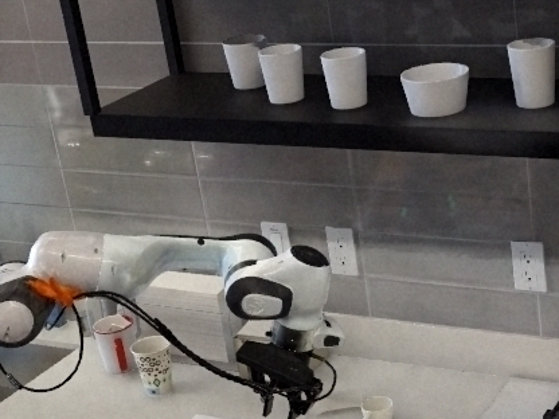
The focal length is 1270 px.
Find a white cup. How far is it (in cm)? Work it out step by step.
Position in the image: (281, 81)
Edges: (264, 78), (302, 70)
Apparent size = √((302 - 264)² + (78 - 70)²) = 39 px
Actual size ≈ 7.3 cm
Distance from the camera = focal length · actual size / apparent size = 1270 · 7.3 / 39 = 237.7 cm
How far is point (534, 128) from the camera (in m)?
2.145
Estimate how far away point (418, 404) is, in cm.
264.6
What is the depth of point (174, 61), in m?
2.750
